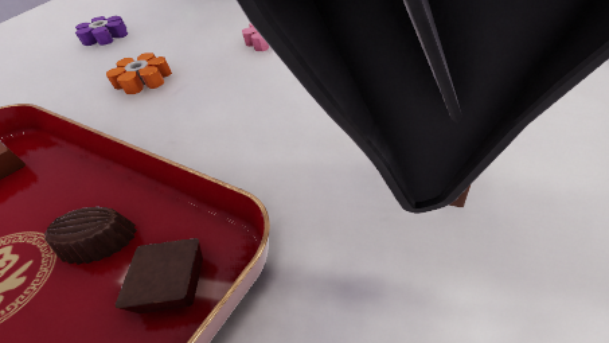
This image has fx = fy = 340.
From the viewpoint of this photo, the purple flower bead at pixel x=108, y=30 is 380 millimetres away.
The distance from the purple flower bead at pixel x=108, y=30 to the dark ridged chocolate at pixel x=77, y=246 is 279 millimetres.
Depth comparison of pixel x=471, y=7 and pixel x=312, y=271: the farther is pixel x=312, y=271.
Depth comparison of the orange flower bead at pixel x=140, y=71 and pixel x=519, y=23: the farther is the orange flower bead at pixel x=140, y=71.
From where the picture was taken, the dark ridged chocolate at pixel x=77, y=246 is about 183 millimetres away.
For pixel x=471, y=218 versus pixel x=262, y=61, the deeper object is pixel x=262, y=61.
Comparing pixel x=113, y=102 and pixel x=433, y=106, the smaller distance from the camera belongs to pixel x=433, y=106.
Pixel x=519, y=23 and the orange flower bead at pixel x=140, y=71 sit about 301 millimetres from each other.
